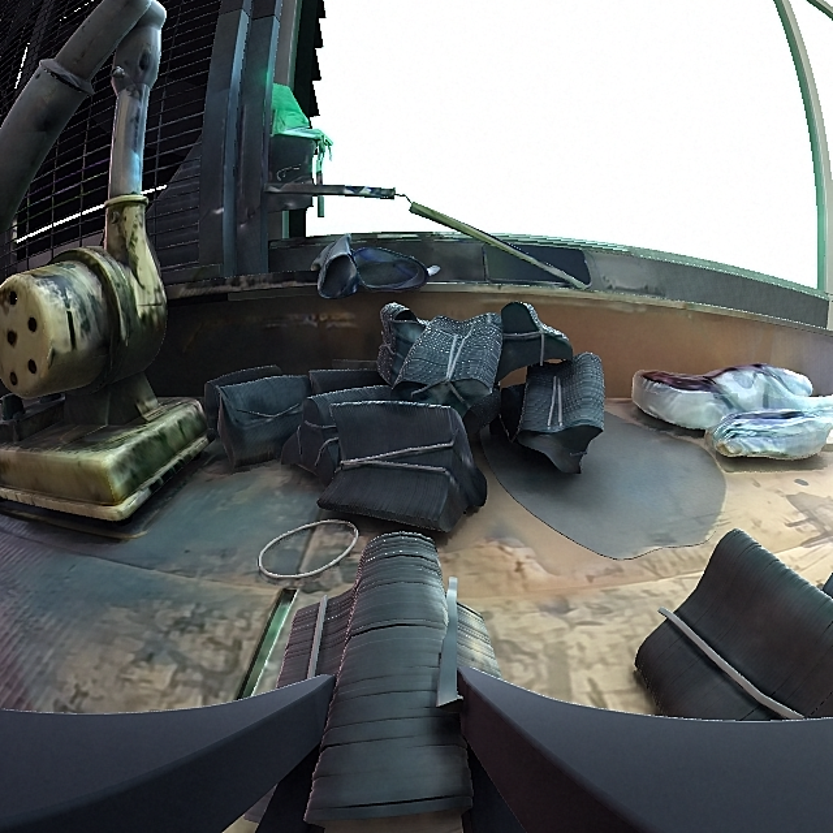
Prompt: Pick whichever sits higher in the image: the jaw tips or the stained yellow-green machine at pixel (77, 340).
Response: The stained yellow-green machine at pixel (77, 340).

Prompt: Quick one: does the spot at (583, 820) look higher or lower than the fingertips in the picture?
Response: Lower.

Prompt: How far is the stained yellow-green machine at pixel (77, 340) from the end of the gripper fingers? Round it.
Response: 30 centimetres.

